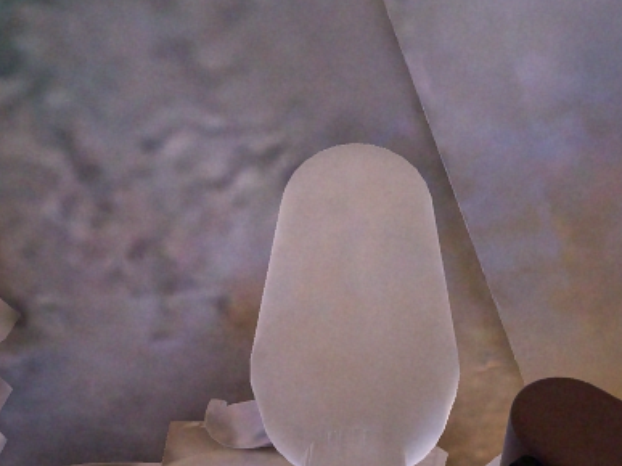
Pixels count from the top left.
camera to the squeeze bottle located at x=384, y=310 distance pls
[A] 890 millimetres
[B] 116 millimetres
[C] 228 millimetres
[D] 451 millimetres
[B] 116 millimetres
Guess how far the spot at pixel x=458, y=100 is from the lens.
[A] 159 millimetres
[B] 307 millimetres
[A] 159 millimetres
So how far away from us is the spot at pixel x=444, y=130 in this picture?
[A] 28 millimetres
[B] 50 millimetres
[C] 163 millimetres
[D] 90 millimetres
[C] 163 millimetres
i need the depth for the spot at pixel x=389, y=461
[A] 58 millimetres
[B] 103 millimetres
[B] 103 millimetres
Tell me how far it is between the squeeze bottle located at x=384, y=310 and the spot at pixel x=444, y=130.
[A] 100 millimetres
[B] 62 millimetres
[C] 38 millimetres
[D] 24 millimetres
[B] 62 millimetres
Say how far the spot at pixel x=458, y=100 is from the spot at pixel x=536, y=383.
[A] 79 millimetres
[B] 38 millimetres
[A] 79 millimetres
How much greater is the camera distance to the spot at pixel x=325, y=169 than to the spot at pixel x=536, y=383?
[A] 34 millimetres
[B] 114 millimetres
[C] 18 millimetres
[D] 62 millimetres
[D] 62 millimetres
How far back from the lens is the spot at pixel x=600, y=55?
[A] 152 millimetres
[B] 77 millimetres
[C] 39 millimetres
[A] 152 millimetres
